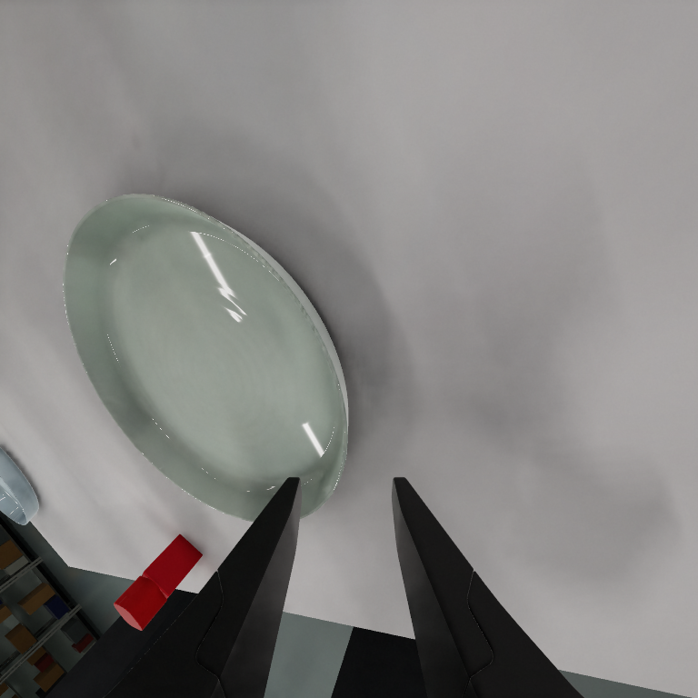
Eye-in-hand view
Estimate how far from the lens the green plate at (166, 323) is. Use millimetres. 166 millimetres
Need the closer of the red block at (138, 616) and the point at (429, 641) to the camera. The point at (429, 641)
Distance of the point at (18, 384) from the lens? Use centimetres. 29.9 centimetres
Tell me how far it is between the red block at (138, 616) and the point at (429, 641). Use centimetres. 29.5 centimetres
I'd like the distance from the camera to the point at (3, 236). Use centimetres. 20.4 centimetres
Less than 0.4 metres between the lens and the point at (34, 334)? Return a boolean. True
